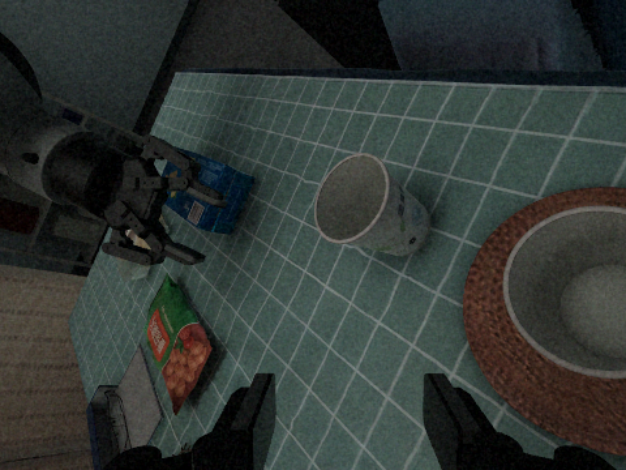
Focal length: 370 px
### the depth at the white paper cup located at (592, 294)? Give it in mm. Reply in plain English.
That's 209 mm.

### For my depth test, please say which of point (586, 247) and the eyeglasses located at (112, 409) is the farther object. Reply in plain English.
The eyeglasses located at (112, 409).

### Would you say point (94, 265) sits under 380 mm away from the camera?
Nope.

### What's the depth of point (77, 340) in this frame? Give it in mm. Reply in plain English.
Approximately 871 mm.

### What is the distance between the camera and point (429, 327)? Give it in mm. Reply in plain English.
Looks like 288 mm.

### What's the z-distance of point (479, 255) from the camera? Give it in mm. Reply in plain English.
Roughly 267 mm from the viewpoint.

### Compared with point (172, 236), is point (447, 402) closer to the camera?
Yep.

